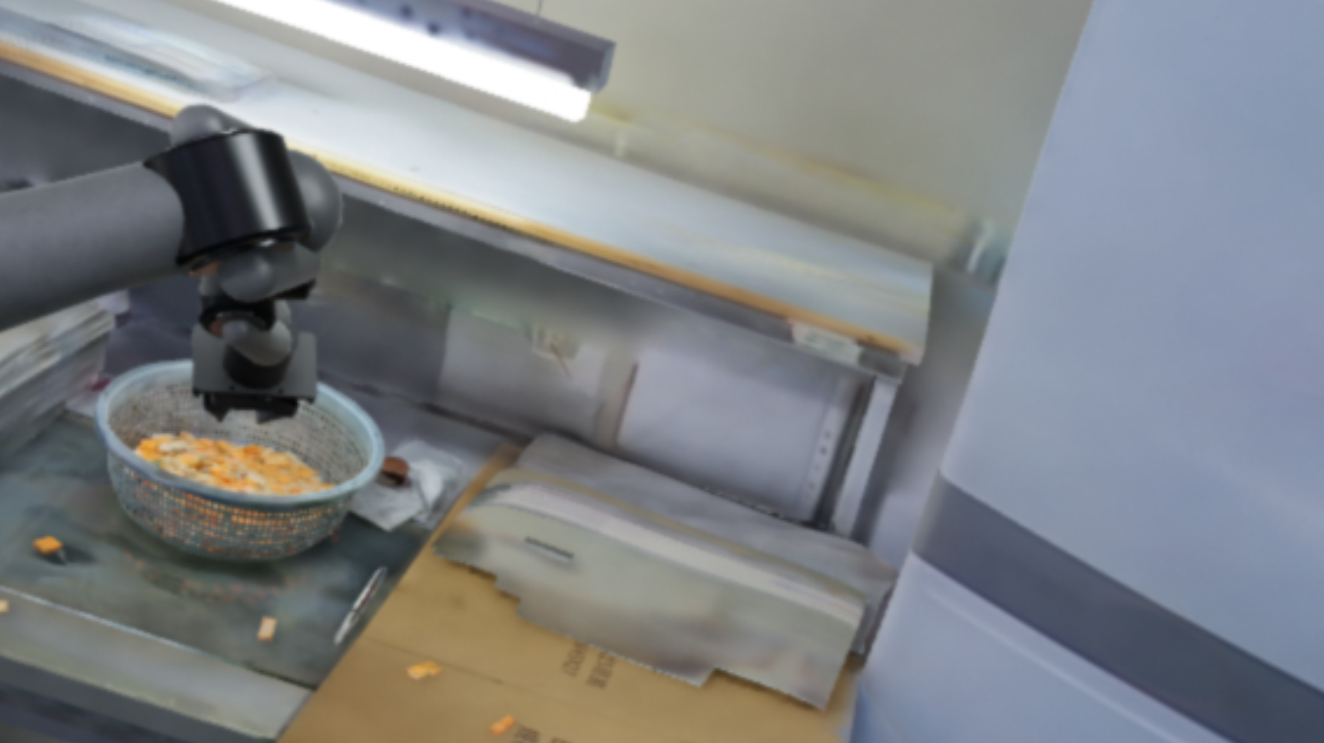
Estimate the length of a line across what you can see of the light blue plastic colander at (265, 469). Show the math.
Actual span ≈ 23.3 cm
Endpoints: (103, 443), (365, 486)
Span in the image = √((365 - 103)² + (486 - 443)²) = 266 px
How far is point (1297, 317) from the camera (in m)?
1.210
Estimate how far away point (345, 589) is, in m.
1.459
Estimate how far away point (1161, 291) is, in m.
1.266
